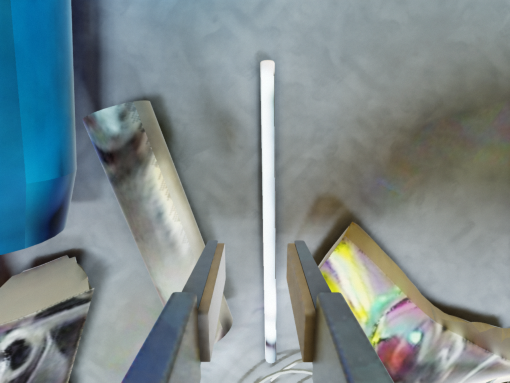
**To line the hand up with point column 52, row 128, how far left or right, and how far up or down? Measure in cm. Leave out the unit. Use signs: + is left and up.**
8.7, 5.7

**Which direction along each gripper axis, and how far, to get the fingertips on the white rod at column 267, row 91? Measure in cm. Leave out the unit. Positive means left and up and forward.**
-0.7, 7.5, 5.5

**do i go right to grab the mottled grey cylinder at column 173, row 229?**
Nope

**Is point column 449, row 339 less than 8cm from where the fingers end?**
Nope

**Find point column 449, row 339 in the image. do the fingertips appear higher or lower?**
Higher

